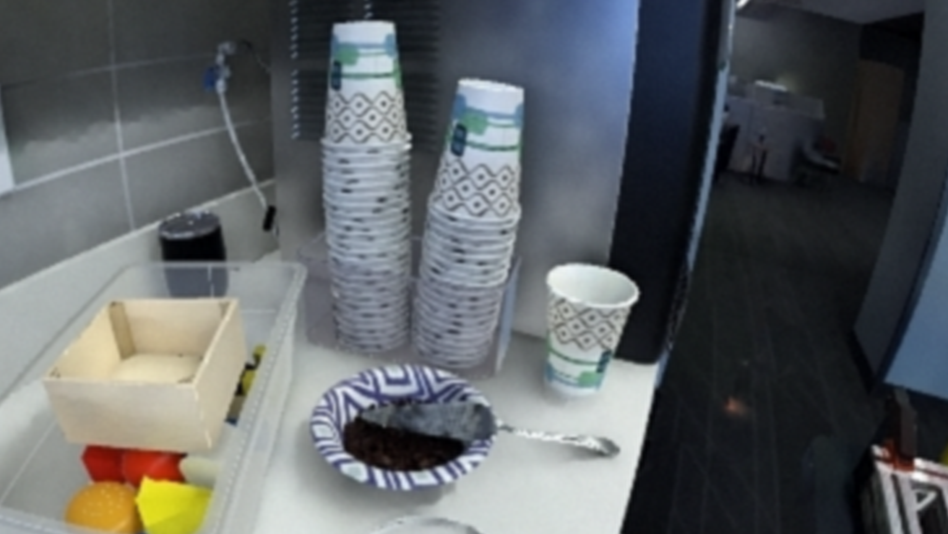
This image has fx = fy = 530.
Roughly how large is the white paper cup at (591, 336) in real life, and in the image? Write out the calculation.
Real span ≈ 13.1 cm
Endpoints: (591, 266), (591, 397)
Span in the image = 397 − 266 = 131 px
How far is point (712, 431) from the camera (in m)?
1.651
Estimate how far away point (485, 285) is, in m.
0.497
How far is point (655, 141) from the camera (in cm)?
46.3
